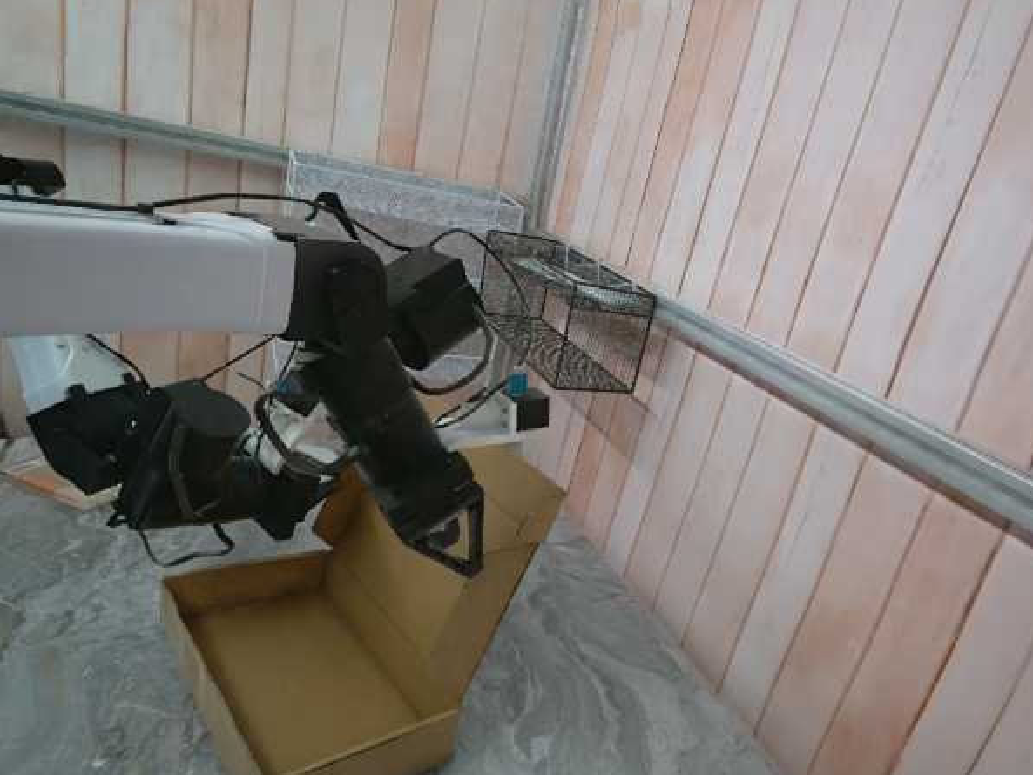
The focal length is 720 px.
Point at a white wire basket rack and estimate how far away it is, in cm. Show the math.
Location: (394, 211)
Edge pixels: (287, 184), (518, 231)
Span in the image = sqrt((518 - 287)^2 + (231 - 184)^2) = 236 px
Real span: about 33.2 cm
Depth = focal length * real span / span in the image = 720 * 33.2 / 236 = 101.3 cm
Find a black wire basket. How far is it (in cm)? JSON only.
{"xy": [591, 307], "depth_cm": 83.0}
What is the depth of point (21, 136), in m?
0.922
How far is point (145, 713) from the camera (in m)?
0.602
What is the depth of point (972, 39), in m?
0.586
